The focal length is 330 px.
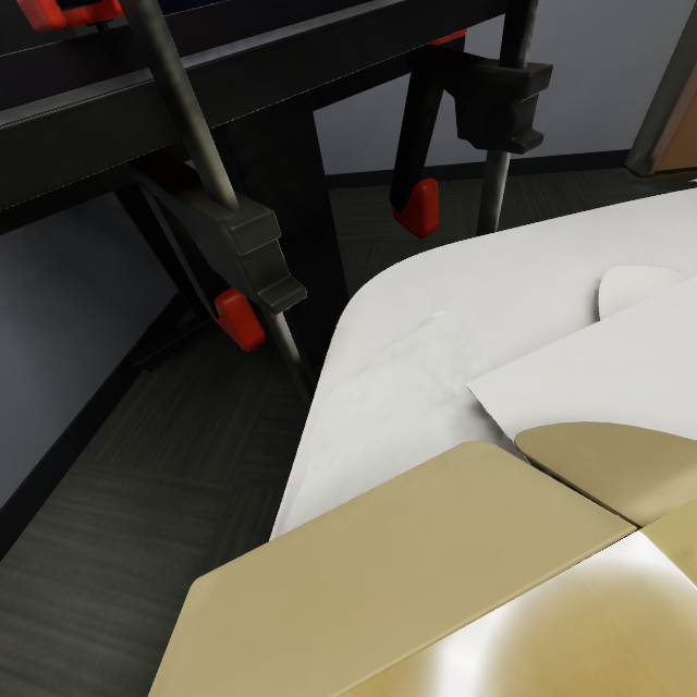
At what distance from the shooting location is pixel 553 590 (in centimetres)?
6.5

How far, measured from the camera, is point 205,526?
0.85 m

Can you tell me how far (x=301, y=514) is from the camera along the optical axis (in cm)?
14.0

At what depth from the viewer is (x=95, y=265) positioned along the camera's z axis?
1087 millimetres

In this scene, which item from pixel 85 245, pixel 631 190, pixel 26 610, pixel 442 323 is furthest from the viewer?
pixel 631 190

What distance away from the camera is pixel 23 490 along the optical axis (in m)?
0.91

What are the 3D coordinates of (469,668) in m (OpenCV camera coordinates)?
(0.023, 0.060, 0.061)

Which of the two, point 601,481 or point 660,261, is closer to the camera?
point 601,481

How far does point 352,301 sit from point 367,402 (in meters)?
0.09

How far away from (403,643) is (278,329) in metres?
0.14

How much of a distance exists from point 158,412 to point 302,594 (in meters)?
1.24

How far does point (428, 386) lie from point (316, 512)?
0.08m

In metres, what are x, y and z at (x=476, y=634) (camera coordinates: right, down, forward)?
(0.025, 0.056, 0.064)

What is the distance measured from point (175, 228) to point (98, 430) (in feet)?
4.08

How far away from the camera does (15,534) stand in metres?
0.90

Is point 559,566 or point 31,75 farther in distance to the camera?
point 31,75

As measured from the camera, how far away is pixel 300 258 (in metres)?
0.33

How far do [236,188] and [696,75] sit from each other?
6.970 ft

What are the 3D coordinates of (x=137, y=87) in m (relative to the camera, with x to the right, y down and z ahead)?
(-0.067, -0.082, 0.103)

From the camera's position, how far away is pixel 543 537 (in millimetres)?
70

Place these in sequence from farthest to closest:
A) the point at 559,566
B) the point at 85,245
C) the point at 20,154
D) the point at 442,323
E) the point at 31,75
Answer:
the point at 85,245, the point at 442,323, the point at 31,75, the point at 20,154, the point at 559,566

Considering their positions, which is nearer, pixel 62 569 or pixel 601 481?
pixel 601 481

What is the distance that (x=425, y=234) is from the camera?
33.9 cm
